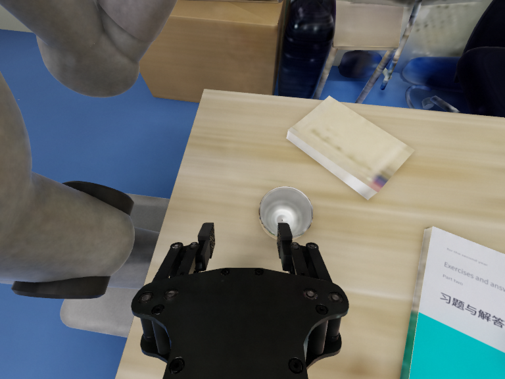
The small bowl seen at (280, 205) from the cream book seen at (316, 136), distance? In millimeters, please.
151 millimeters.

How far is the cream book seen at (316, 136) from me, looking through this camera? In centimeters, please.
41.4 centimeters.

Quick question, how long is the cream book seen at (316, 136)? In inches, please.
7.4 inches.

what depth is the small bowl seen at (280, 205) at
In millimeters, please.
373 millimeters.

